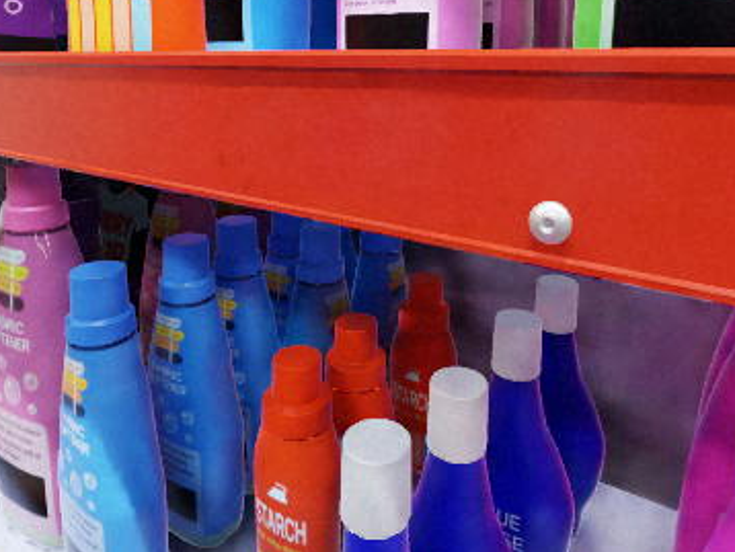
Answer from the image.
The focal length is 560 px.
Tell me the distance from the camera to point [543, 33]. In cm, please. No need to be exact. Answer in JSON.
Answer:
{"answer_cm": 27}
Tell me how far it is between point [44, 79] and point [56, 516]. In cm, please. No need to be exact. Answer in JSON.
Answer:
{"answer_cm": 32}
Distance from camera: which is greater, point [489, 321] or point [44, 79]? Answer in JSON.
Answer:
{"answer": "point [489, 321]"}
How far does the camera sit from point [120, 273]? In cm, please. No need to be exact. Answer in JSON.
Answer:
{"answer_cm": 34}
Identify the one closer to the camera: point [56, 516] or point [95, 442]. Answer in JSON.
Answer:
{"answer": "point [95, 442]"}
What's the camera's distance to point [514, 401]? In cm, please. No need to be exact. Answer in JSON.
Answer:
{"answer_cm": 35}
Can you estimate how far point [543, 33] is from point [120, 273]? In cm, please. No need to be exact. Answer in JSON.
Answer:
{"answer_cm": 28}
